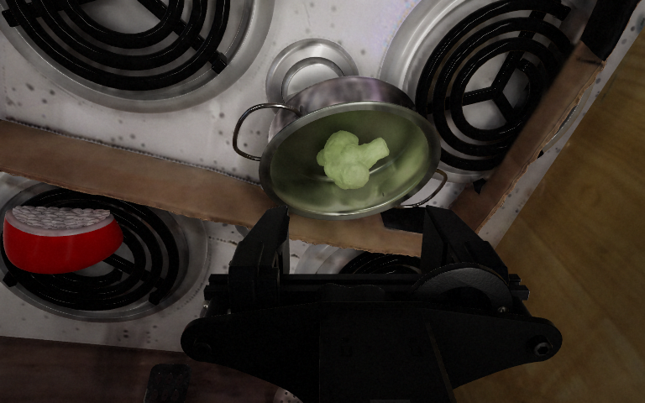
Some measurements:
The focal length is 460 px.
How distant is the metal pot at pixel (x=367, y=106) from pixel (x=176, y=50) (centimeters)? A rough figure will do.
9 centimeters.
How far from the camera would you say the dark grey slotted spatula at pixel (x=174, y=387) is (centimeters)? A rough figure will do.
30 centimeters.
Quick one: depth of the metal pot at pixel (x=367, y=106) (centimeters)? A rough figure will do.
20 centimeters.
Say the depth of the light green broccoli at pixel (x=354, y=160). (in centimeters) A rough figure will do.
24 centimeters.
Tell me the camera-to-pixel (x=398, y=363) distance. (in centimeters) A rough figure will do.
10 centimeters.
